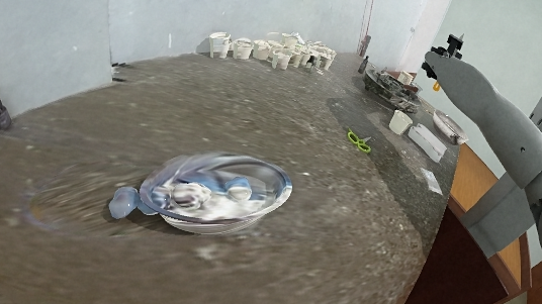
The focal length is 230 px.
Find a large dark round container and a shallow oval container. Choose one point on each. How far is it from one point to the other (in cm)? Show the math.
Large dark round container: pixel (378, 79), depth ≈ 66.8 cm
Shallow oval container: pixel (232, 186), depth ≈ 26.5 cm
Offset across the image ≈ 55.6 cm
Depth offset = 66.8 − 26.5 = 40.3 cm
Straight-line distance = √(offset across the image² + depth offset²) = √(55.6² + 40.3²) = 68.7 cm
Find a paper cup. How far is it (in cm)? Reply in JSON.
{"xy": [220, 40], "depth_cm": 55.8}
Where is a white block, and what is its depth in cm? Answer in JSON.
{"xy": [429, 139], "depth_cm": 53.0}
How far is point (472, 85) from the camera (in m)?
0.272
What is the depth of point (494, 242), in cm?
43.6
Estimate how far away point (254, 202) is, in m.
0.271
